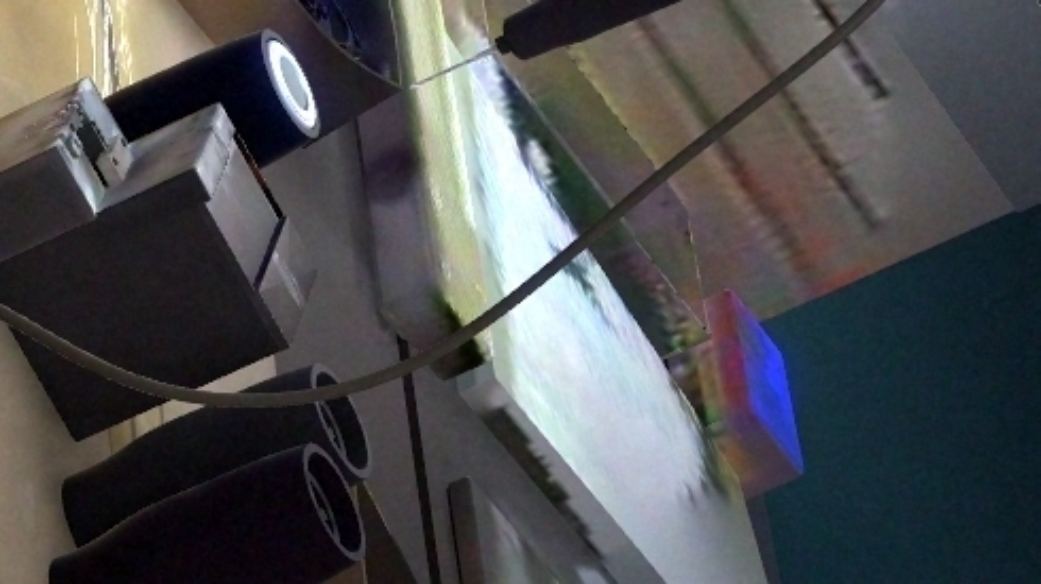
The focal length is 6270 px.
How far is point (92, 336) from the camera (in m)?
3.738
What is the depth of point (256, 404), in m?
3.468
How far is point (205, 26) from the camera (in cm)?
432.7
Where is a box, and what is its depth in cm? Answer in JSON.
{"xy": [73, 224], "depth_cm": 371.5}
